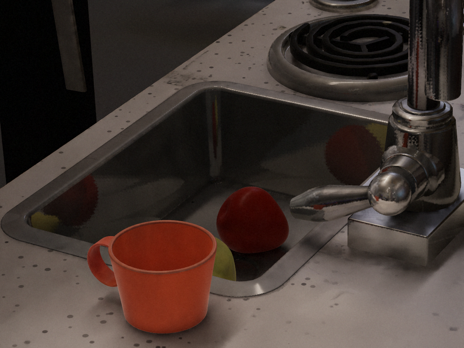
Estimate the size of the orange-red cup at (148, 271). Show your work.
Actual span ≈ 6.3 cm
Edge pixels: (140, 329), (156, 220)
Span in the image = √((156 - 140)² + (329 - 220)²) = 110 px
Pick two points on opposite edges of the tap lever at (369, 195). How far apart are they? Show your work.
Actual span ≈ 7.4 cm
Edge pixels: (305, 220), (424, 174)
Span in the image = √((424 - 305)² + (220 - 174)²) = 128 px
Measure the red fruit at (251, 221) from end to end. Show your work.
Actual span ≈ 4.3 cm
Edge pixels: (219, 237), (280, 207)
Span in the image = √((280 - 219)² + (237 - 207)²) = 68 px
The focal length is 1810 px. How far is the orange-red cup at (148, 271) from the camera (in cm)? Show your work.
Distance from the camera = focal length · actual span / span in the image = 1810 · 6.3 / 110 = 103.7 cm
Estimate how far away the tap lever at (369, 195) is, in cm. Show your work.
Distance from the camera = focal length · actual span / span in the image = 1810 · 7.4 / 128 = 104.6 cm
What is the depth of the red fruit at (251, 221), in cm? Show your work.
Distance from the camera = focal length · actual span / span in the image = 1810 · 4.3 / 68 = 114.5 cm
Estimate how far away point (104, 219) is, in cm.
115.2
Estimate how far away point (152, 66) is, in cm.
269.1
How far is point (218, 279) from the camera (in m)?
1.007
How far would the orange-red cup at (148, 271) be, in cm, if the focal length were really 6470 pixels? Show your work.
Distance from the camera = focal length · actual span / span in the image = 6470 · 6.3 / 110 = 370.6 cm
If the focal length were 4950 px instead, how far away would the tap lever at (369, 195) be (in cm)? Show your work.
Distance from the camera = focal length · actual span / span in the image = 4950 · 7.4 / 128 = 286.2 cm
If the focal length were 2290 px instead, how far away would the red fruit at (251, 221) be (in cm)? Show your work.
Distance from the camera = focal length · actual span / span in the image = 2290 · 4.3 / 68 = 144.8 cm
